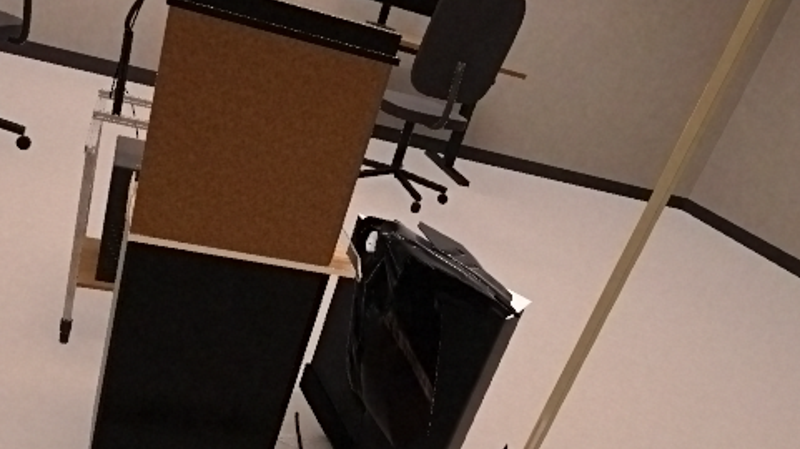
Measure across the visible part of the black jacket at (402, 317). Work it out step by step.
True size ≈ 39.6 cm
Edges: (351, 384), (460, 243)
Size in the image = sqrt((460 - 351)^2 + (384 - 243)^2) = 178 px
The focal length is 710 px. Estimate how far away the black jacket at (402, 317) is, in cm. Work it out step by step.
Depth = focal length * true size / size in the image = 710 * 39.6 / 178 = 158.0 cm
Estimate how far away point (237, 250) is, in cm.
119.6
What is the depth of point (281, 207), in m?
1.18
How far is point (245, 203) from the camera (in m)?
1.16
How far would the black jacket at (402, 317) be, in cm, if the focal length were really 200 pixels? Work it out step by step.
Depth = focal length * true size / size in the image = 200 * 39.6 / 178 = 44.5 cm
